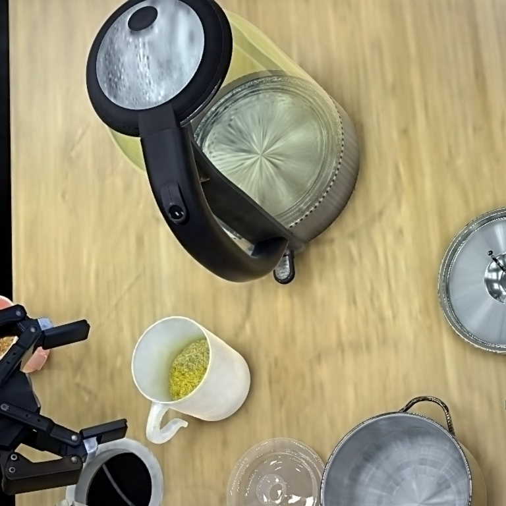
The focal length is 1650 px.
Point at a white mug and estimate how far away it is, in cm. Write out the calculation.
Pixel: (153, 354)
Edge pixels: (139, 390), (236, 351)
Size in the image = √((236 - 139)² + (390 - 351)²) = 105 px
Physical size ≈ 8.9 cm
Distance from the camera = focal length × physical size / size in the image = 1650 × 8.9 / 105 = 139.9 cm
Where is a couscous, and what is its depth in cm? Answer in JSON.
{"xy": [193, 349], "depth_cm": 137.6}
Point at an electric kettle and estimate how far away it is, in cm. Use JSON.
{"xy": [228, 151], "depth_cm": 123.9}
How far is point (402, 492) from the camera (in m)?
1.28
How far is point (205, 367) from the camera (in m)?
1.36
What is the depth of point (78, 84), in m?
1.55
